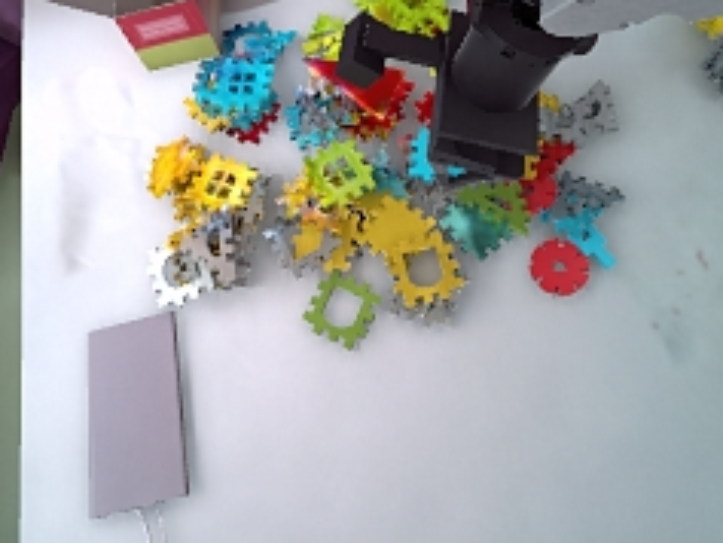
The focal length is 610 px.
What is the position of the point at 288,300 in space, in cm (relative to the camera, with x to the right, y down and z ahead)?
(-5.9, 1.8, 50.2)

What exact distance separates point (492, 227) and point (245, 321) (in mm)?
213

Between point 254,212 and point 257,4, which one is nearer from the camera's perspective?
point 254,212

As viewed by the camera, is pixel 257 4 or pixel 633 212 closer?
pixel 633 212

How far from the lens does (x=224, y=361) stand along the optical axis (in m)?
0.494

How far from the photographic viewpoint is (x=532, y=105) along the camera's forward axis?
1.270 feet

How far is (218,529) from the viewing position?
1.516ft

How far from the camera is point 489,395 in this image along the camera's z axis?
0.468 metres

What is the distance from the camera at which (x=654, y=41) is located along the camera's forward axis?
1.758ft

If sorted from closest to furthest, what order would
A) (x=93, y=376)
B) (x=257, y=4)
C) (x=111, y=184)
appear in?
(x=93, y=376) → (x=111, y=184) → (x=257, y=4)

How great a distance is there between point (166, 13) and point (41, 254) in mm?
241

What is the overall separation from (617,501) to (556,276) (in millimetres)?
151

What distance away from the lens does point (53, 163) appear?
56.3 cm

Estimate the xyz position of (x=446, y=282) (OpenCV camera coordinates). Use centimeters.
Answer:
(6.4, 0.3, 46.8)

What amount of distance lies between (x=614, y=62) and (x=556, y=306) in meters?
0.238

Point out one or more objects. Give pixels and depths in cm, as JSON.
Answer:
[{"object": "green window tile", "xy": [340, 190], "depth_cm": 48.5}, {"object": "flat rectangular slab", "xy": [154, 422], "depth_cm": 47.7}]

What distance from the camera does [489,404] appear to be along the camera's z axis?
1.528 feet

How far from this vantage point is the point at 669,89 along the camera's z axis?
0.521 meters
